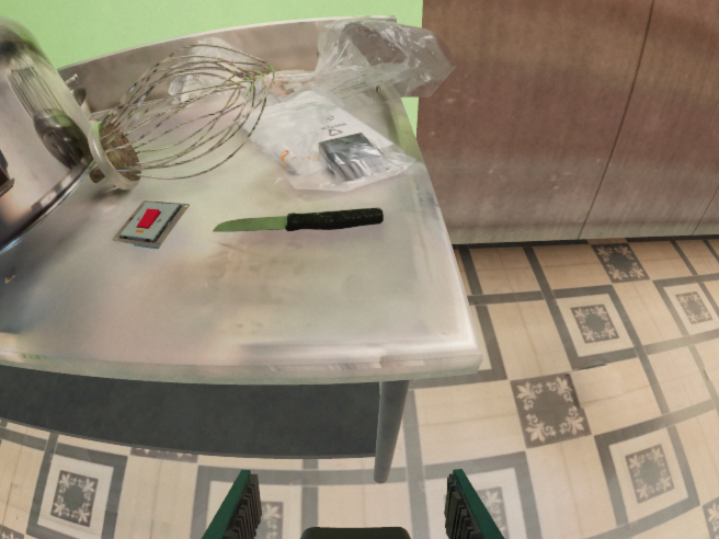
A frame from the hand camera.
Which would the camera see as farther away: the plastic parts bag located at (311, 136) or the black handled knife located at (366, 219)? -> The plastic parts bag lies farther out.
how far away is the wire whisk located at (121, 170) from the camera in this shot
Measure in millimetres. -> Somewhere near 493 mm.
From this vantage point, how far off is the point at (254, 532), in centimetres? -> It's roughly 13.5 cm from the lens.
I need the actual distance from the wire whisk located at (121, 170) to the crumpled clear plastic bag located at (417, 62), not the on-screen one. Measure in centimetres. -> Somewhere around 57.0 cm.
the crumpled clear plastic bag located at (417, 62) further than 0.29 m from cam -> yes
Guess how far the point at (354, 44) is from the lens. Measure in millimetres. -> Roughly 687 mm from the viewpoint.
